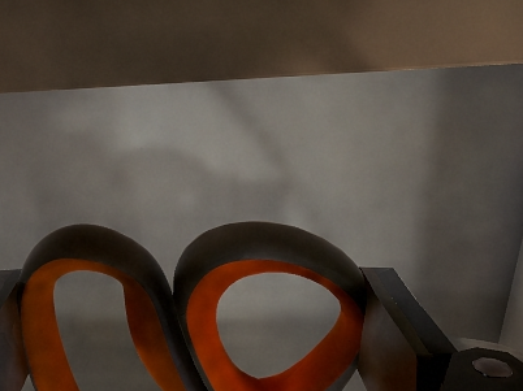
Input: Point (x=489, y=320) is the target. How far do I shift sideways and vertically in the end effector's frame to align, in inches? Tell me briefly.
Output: Shift 4.8 inches right and 2.2 inches down.
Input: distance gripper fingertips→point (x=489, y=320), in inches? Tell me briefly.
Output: The gap is 6.7 inches.
